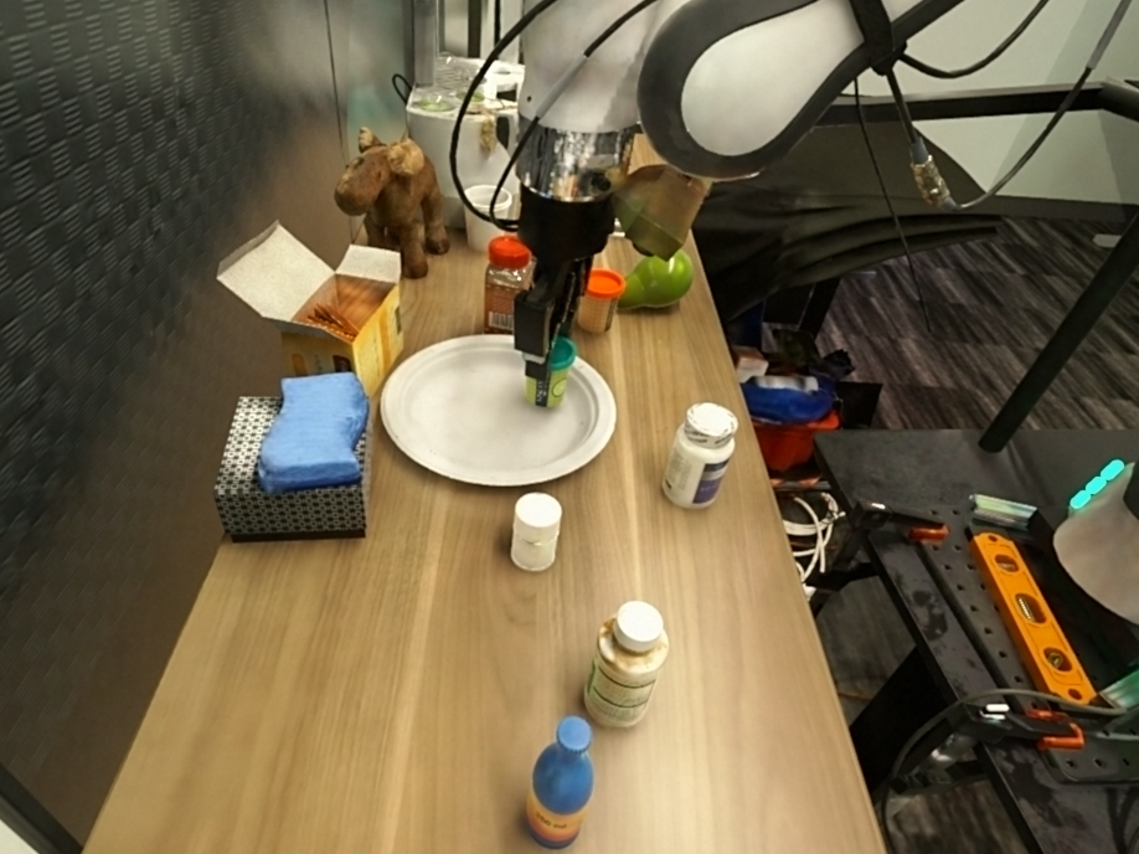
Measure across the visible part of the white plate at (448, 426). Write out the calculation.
Real size ≈ 21.5 cm
Opposite edges: (381, 410), (615, 410)
Apparent size = 615 - 381 = 234 px
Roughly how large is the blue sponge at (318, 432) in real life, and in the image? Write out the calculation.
Real size ≈ 7.7 cm
Opposite edges: (263, 438), (364, 428)
Apparent size = sqrt((364 - 263)^2 + (438 - 428)^2) = 101 px
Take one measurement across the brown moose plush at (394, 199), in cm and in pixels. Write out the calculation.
Real size ≈ 11.3 cm
Opposite edges: (366, 231), (430, 160)
Apparent size = sqrt((430 - 366)^2 + (231 - 160)^2) = 96 px
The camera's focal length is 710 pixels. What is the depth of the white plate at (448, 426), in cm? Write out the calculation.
Depth = focal length * real size / apparent size = 710 * 21.5 / 234 = 65.2 cm
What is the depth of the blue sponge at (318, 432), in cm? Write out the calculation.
Depth = focal length * real size / apparent size = 710 * 7.7 / 101 = 54.1 cm
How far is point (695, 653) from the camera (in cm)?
50.1
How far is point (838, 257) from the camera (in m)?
1.458
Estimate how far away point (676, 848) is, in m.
0.407
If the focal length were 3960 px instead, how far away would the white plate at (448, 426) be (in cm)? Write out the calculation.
Depth = focal length * real size / apparent size = 3960 * 21.5 / 234 = 363.8 cm
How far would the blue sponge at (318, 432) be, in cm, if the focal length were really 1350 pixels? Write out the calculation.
Depth = focal length * real size / apparent size = 1350 * 7.7 / 101 = 102.9 cm
